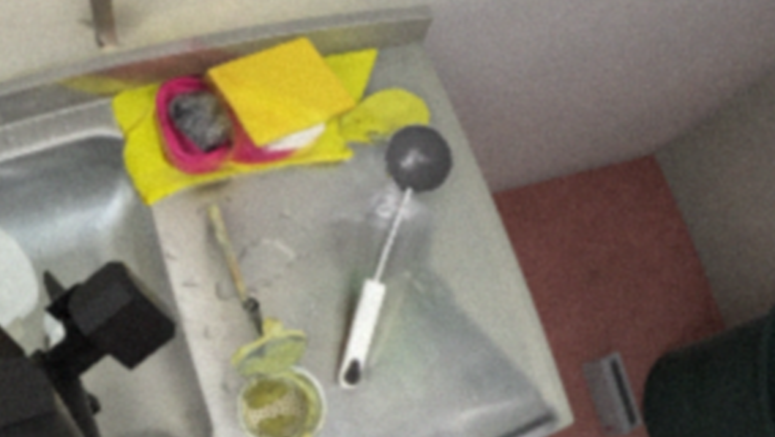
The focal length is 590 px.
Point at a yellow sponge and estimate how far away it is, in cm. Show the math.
Pixel: (268, 83)
Edges: (231, 109), (332, 71)
Span in the image = √((332 − 231)² + (109 − 71)²) = 108 px
Physical span ≈ 12.5 cm
Distance from the camera = focal length × physical span ÷ span in the image = 590 × 12.5 ÷ 108 = 68.3 cm
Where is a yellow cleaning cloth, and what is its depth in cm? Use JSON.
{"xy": [140, 143], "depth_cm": 66.5}
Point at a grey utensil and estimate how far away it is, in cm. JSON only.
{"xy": [416, 173], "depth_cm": 72.3}
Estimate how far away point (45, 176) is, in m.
0.702
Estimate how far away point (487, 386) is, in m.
0.667
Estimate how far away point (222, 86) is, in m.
0.659
